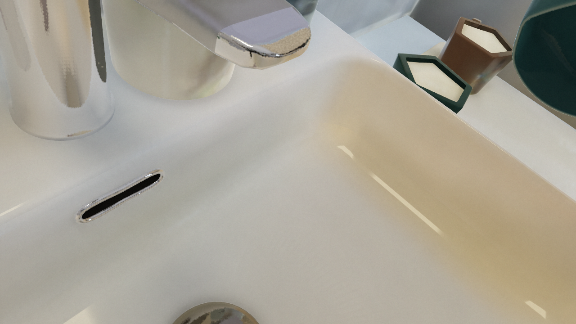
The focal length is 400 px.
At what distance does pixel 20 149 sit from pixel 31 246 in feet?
0.163

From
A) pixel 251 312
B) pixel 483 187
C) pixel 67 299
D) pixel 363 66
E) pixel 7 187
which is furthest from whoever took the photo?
pixel 363 66

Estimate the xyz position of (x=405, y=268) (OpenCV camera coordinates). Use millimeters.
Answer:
(95, 87, 328)

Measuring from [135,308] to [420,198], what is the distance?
0.816ft

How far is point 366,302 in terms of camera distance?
0.994 ft

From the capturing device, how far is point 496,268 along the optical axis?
1.115ft

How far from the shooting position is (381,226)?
34.9 centimetres

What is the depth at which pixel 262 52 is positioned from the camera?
96 mm

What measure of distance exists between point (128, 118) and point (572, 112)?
0.989 feet

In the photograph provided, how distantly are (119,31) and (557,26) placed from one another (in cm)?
31.0

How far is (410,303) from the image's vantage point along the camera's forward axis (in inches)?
12.22

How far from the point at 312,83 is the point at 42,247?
22.3cm

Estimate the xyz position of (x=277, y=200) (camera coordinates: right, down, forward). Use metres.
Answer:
(-0.009, 0.032, 0.338)

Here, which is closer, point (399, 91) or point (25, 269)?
point (25, 269)

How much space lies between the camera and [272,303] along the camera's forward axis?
0.286 m

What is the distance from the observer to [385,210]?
1.181 feet

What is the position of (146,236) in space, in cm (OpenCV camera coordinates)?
(-9.6, 5.1, 27.5)

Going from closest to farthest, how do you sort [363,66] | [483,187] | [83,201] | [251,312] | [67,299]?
[83,201] < [67,299] < [251,312] < [483,187] < [363,66]

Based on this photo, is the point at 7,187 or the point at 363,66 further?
the point at 363,66

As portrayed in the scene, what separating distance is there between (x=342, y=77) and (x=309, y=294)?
0.187 metres

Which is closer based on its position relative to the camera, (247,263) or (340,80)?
(247,263)

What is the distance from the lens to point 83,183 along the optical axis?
0.207m

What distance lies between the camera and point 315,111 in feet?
1.210
